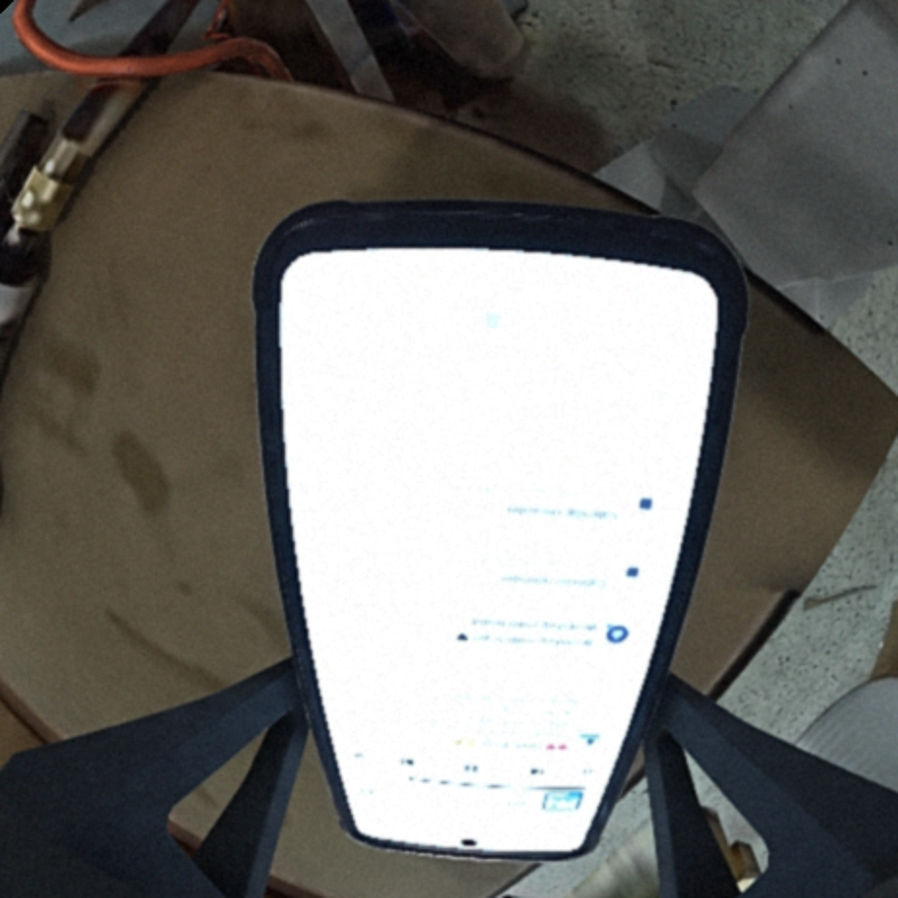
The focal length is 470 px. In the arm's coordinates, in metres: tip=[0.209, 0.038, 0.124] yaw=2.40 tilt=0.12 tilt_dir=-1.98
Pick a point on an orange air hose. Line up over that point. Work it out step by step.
Orange air hose: at (266, 57)
Where the gripper would land: (493, 586)
Gap right in the picture ≈ -0.130 m
Gap up in the picture ≈ 0.241 m
Picture right, in the arm's axes = (cos(yaw), sin(yaw)) = (cos(2.40), sin(2.40)) = (-0.737, 0.675)
Picture up, in the arm's axes = (-sin(yaw), cos(yaw)) = (-0.675, -0.737)
Move = gap right · picture right + gap up · picture up = -0.130 · (-0.737, 0.675) + 0.241 · (-0.675, -0.737) = (-0.067, -0.265) m
Goal = tip + move = (0.209, 0.038) + (-0.067, -0.265) = (0.142, -0.227) m
Distance to move = √((-0.067)² + (-0.265)²) = 0.273 m
Lined up before moving (within 0.02 m)? 0.273 ≥ 0.02, so no
